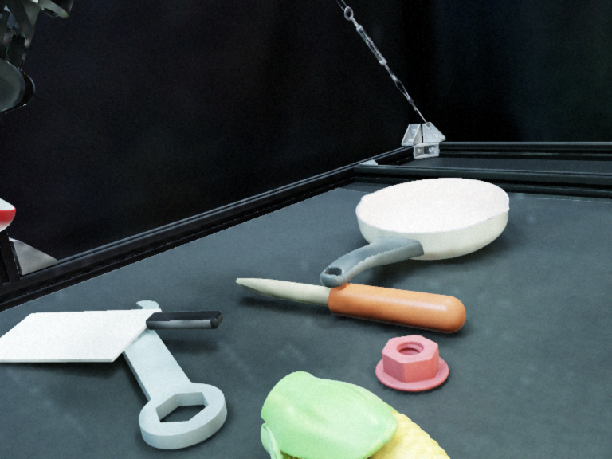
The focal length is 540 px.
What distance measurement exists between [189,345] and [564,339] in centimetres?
20.4

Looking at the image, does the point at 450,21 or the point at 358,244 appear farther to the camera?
the point at 450,21

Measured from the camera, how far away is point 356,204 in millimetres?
587

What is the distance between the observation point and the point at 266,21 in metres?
0.597

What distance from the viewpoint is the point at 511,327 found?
29.1 cm

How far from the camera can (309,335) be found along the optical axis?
12.25 inches

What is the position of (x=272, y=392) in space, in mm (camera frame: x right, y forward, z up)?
(-12, 195, -59)

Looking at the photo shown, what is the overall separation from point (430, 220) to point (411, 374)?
9.49 inches

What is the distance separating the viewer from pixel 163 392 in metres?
0.256

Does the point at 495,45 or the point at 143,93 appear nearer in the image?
the point at 143,93

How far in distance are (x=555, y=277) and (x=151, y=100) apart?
375 millimetres

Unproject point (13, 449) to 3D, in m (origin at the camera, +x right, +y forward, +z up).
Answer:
(-0.131, 0.241, -0.098)

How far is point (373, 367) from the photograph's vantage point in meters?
0.270

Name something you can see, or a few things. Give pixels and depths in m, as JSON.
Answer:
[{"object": "grey wrench", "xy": [145, 366], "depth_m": 0.282}, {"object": "red hexagonal toy", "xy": [413, 357], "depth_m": 0.248}, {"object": "white toy cleaver", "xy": [82, 340], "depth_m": 0.319}, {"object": "frying pan", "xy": [408, 225], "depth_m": 0.465}, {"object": "toy vegetable", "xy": [349, 418], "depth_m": 0.163}]

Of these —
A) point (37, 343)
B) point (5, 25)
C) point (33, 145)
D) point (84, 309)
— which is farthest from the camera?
point (33, 145)

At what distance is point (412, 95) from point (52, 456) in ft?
2.271

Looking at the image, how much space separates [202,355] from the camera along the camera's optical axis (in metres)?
0.303

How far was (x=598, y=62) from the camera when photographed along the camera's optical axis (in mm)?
663
